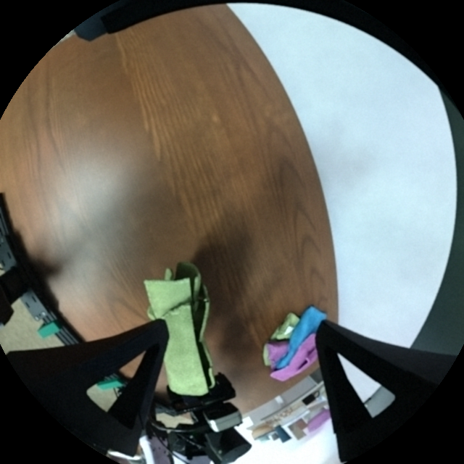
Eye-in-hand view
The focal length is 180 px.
1. What is the two-direction offset between the gripper axis and the folded green cloth at (192, 364)?
4.8 cm left; 9.5 cm down.
2. Operator question: how far should I jog the arm left/right and up/down to center on the surface at (181, 159)?
10.9 cm left; 13.5 cm up.
3. Going 2 cm along the direction the fingers point: short of the folded green cloth at (192, 364) still? Answer yes or no.
Yes.
4. What's the distance from my viewpoint to the surface at (220, 267)?
Approx. 36.3 cm.
5. The surface at (62, 291) closer than 20 cm to the fingertips? Answer yes or no.
No.
